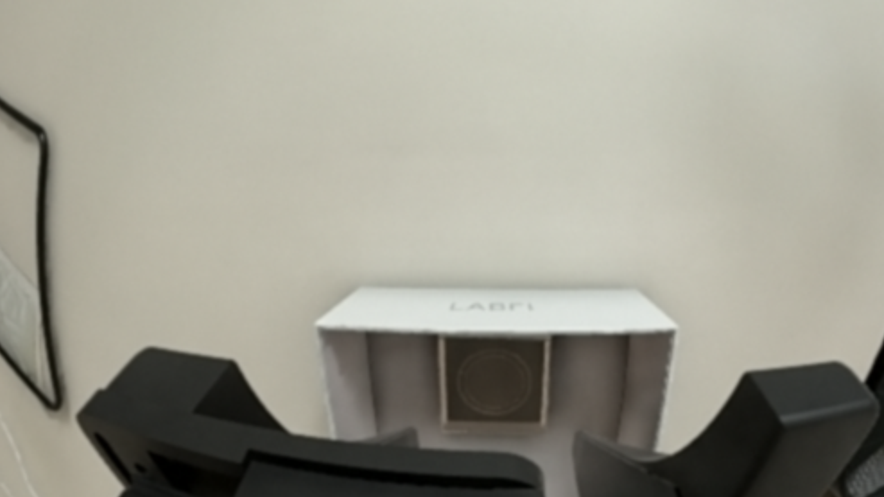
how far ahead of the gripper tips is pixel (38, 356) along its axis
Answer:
It's 24 millimetres.
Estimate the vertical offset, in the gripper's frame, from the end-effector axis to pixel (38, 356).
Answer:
Go 23 millimetres down.
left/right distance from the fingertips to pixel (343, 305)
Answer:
Maybe 54 millimetres to the left.
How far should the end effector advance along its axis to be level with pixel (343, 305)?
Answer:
Around 18 millimetres forward.
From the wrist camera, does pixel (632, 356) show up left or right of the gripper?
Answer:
Right for pixel (632, 356).
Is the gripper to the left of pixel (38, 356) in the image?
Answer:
No
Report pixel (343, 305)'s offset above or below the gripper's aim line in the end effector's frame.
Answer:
Target offset 47 millimetres up.
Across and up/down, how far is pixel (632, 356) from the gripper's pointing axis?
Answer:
The gripper should go 55 millimetres to the right and 16 millimetres up.
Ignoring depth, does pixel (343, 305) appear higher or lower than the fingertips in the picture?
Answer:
Pixel (343, 305) is higher in the picture.
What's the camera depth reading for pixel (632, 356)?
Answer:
I'd say 170 millimetres.
